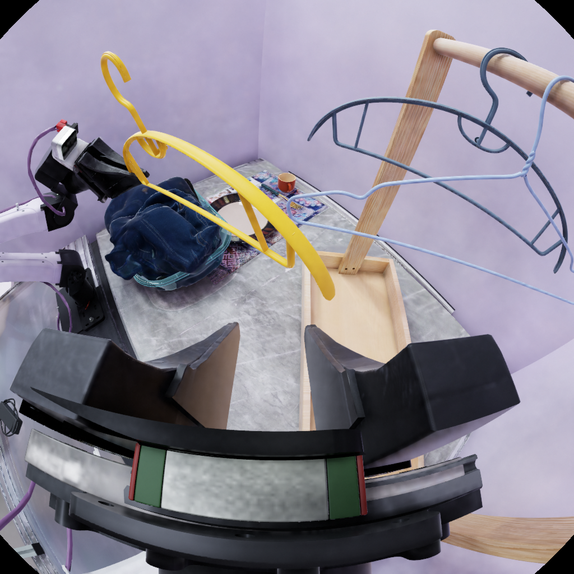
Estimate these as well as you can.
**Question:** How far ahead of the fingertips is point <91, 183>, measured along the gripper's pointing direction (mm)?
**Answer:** Point <91, 183>: 284 mm.

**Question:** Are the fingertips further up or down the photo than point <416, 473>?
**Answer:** The fingertips are further up in the photo.

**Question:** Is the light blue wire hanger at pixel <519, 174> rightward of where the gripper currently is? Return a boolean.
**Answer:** true

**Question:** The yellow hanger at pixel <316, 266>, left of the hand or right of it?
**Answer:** Right!

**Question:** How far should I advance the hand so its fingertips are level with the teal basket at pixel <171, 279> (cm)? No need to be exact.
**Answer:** About 28 cm.

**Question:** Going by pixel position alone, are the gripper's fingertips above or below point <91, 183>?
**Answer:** The gripper's fingertips appear below point <91, 183> in the photo.

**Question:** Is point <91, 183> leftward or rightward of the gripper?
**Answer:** Point <91, 183>? left.

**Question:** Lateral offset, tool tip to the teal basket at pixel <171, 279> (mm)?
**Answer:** It's 230 mm to the left.

